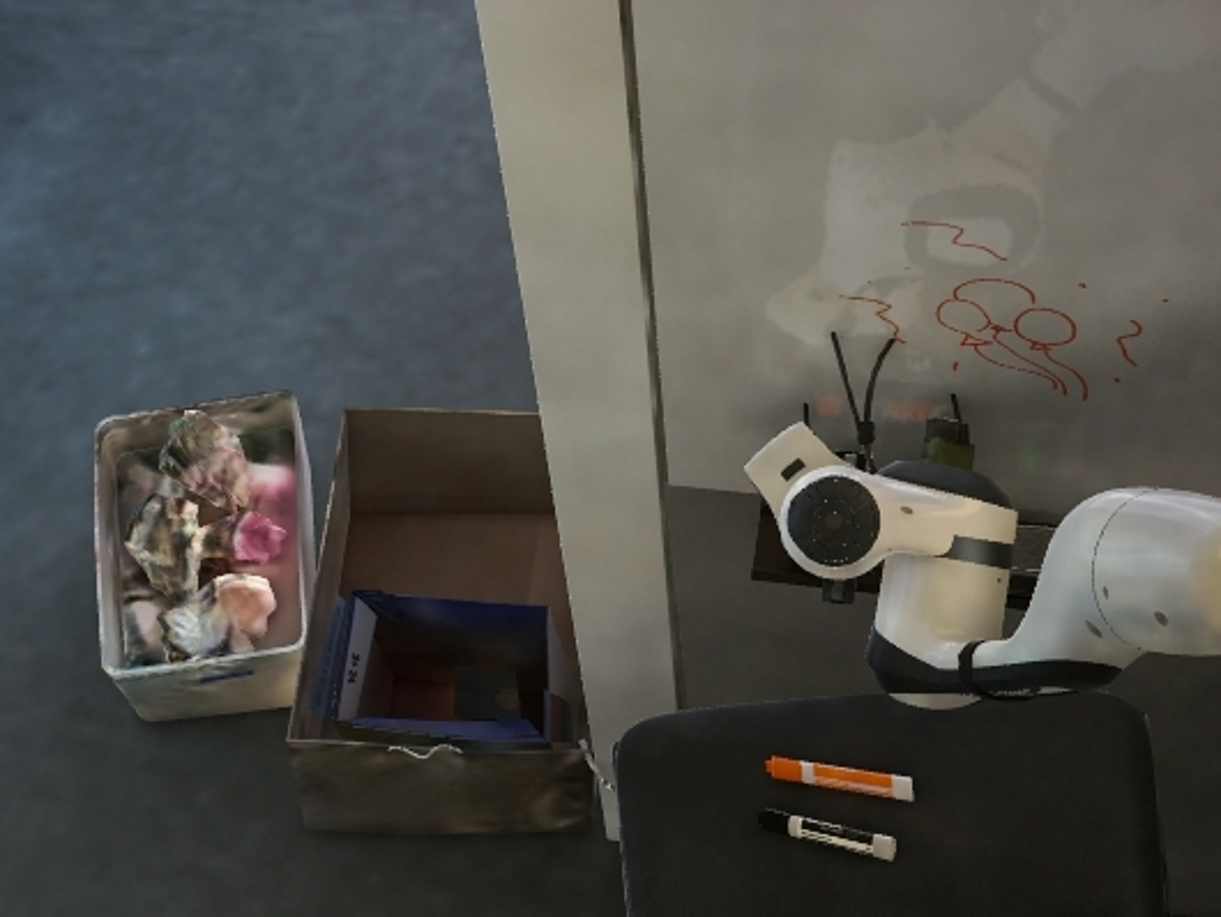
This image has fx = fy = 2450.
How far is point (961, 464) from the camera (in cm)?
199.1
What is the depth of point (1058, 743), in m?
2.22
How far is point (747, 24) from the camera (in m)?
1.65
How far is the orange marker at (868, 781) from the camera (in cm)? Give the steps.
True size ≈ 9.9 cm
Edges: (801, 770), (911, 789)
Size in pixels = √((911 - 801)² + (789 - 770)²) = 112 px
Depth = focal length × true size / size in pixels = 2450 × 9.9 / 112 = 216.6 cm
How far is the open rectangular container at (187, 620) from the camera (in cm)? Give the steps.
True size ≈ 40.5 cm
Edges: (197, 403), (213, 716)
Size in pixels = √((213 - 197)² + (716 - 403)²) = 313 px
Depth = focal length × true size / size in pixels = 2450 × 40.5 / 313 = 317.0 cm
